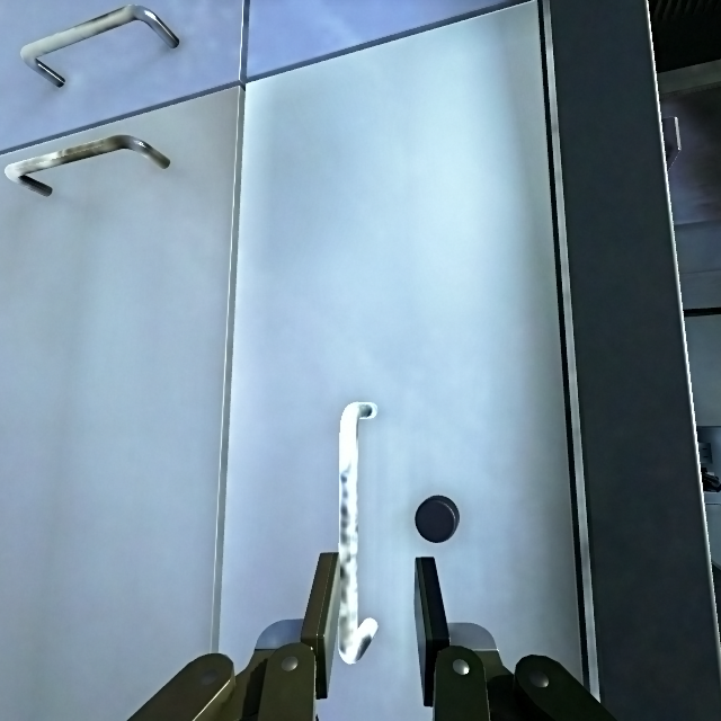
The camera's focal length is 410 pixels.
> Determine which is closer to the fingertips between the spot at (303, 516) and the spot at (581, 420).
the spot at (303, 516)
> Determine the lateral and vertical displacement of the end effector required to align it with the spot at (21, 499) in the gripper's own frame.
left by 0.224 metres; down by 0.029 metres
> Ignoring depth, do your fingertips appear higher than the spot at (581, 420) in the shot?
no
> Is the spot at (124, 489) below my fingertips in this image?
no
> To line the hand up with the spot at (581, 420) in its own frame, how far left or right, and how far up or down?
right by 0.079 metres; up by 0.051 metres
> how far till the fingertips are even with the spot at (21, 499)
approx. 0.105 metres
